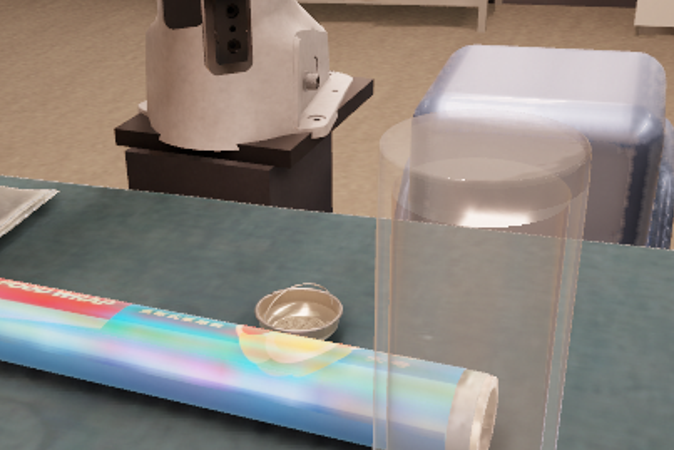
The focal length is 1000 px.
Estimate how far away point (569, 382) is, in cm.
53.1
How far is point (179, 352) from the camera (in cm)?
50.6
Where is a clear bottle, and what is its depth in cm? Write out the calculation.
Location: (492, 360)
Edges: (375, 346), (568, 349)
Size in the image = sqrt((568 - 375)^2 + (349 - 346)^2) = 193 px
True size ≈ 6.4 cm
Distance = focal length * true size / size in the image = 1000 * 6.4 / 193 = 33.2 cm
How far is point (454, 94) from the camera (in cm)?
86.6
